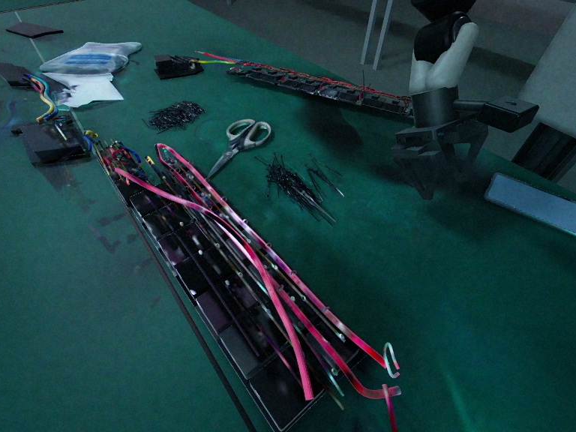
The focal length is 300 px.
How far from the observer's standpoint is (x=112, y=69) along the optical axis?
0.760m

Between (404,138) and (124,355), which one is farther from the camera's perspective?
(404,138)

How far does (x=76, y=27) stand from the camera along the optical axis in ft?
3.260

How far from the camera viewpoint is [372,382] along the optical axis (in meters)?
0.311

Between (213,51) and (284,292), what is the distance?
0.818 m

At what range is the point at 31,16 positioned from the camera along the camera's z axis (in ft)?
3.475

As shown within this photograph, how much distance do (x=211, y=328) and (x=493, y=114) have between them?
39.6cm

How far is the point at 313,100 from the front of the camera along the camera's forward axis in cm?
69.6

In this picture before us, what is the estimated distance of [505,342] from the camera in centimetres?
34.2

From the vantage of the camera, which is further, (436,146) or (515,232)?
(436,146)

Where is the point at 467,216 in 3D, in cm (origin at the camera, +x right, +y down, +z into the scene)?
(27.4, 0.1, 46.7)

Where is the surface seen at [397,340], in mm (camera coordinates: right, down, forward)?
(122, 140, 339)

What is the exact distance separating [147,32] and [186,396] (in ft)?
3.594

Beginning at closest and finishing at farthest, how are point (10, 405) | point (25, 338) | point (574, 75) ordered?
point (10, 405)
point (25, 338)
point (574, 75)

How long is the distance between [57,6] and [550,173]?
1748 mm

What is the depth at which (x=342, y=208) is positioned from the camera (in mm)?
472

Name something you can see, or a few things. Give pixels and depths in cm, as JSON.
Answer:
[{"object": "mobile phone", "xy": [535, 203], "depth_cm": 47.7}, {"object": "long black strip", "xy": [303, 306], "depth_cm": 32.9}, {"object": "black wiring assembly", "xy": [175, 67], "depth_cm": 75.9}, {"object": "white paper sheet", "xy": [92, 91], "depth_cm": 69.4}]

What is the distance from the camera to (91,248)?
1.338 feet
